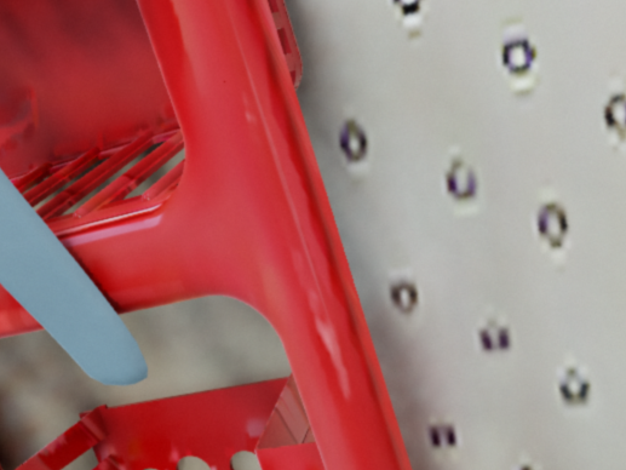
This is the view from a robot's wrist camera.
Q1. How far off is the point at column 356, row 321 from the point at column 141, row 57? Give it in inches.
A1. 3.9 inches

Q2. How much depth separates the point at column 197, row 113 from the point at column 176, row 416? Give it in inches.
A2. 4.0 inches

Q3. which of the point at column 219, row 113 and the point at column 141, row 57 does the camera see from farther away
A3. The point at column 141, row 57

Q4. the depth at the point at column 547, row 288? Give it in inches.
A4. 8.0 inches

